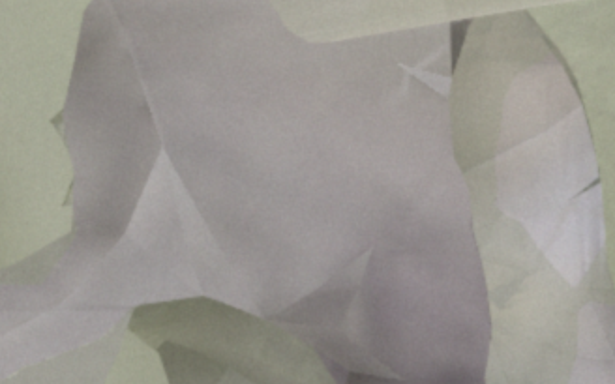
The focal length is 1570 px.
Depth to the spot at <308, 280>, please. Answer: 15.8 centimeters
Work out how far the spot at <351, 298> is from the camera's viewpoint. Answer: 15.8 centimeters
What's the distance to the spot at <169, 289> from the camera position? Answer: 15.6 centimeters
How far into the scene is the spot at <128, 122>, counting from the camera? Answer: 14.5 centimeters
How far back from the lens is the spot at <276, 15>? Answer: 14.6 centimeters
